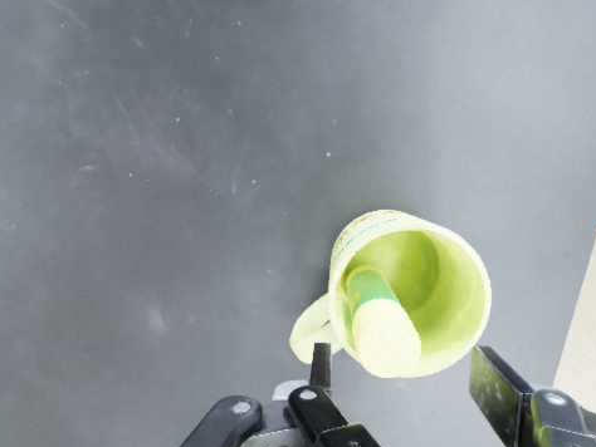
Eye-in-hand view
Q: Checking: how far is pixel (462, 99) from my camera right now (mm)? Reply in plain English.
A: About 274 mm.
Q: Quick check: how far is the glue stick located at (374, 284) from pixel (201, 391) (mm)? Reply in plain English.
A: Straight line: 183 mm.
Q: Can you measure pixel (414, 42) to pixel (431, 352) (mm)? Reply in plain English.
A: 211 mm
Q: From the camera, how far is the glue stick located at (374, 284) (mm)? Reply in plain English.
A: Depth: 231 mm.
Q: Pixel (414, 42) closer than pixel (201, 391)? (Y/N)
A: Y
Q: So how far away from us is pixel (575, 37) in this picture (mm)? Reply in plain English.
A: About 263 mm.
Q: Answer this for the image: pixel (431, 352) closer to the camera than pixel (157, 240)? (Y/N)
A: Y
